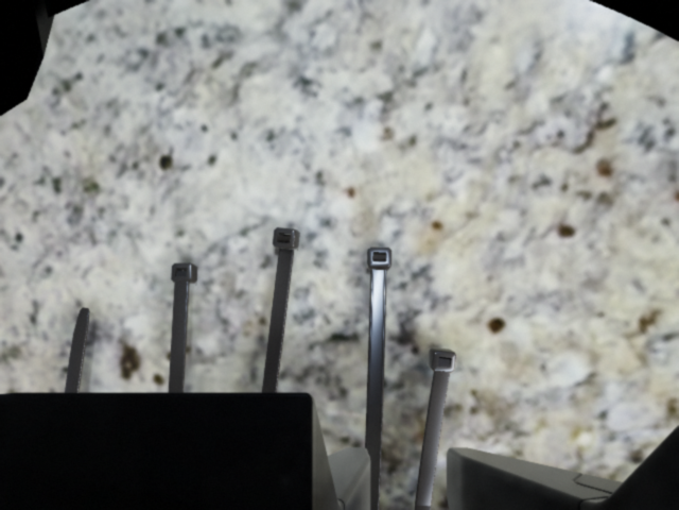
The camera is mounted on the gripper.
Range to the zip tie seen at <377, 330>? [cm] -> 16.1 cm
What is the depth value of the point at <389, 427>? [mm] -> 170 mm
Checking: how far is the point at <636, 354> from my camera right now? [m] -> 0.155 m
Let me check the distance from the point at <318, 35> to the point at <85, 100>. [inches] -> 3.2 in
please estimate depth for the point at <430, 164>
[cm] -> 16.4 cm
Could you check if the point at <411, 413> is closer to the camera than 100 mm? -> no
